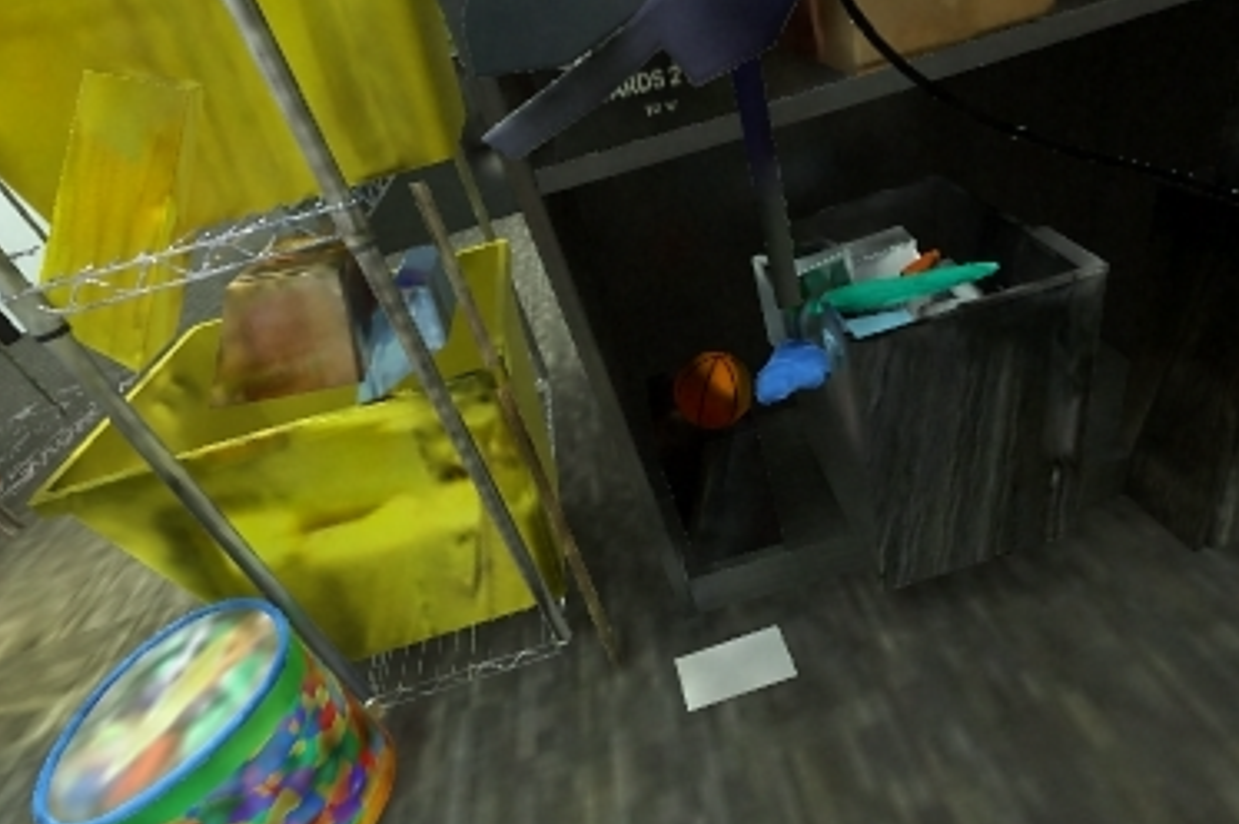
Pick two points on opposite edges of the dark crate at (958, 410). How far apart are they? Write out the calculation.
Physical span ≈ 56.6 cm
Edge pixels: (890, 189), (1001, 554)
Span in the image = sqrt((1001 - 890)^2 + (554 - 189)^2) = 382 px
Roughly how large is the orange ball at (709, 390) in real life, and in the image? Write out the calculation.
Physical span ≈ 10.7 cm
Edge pixels: (675, 390), (754, 390)
Span in the image = 754 - 675 = 79 px
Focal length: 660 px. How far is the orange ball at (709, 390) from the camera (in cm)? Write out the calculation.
Depth = focal length * physical span / span in the image = 660 * 10.7 / 79 = 89.4 cm
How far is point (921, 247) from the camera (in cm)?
107.9
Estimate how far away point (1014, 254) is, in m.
0.853
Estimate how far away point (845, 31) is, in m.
0.661
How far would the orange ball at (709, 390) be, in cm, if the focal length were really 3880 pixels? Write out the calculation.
Depth = focal length * physical span / span in the image = 3880 * 10.7 / 79 = 525.5 cm
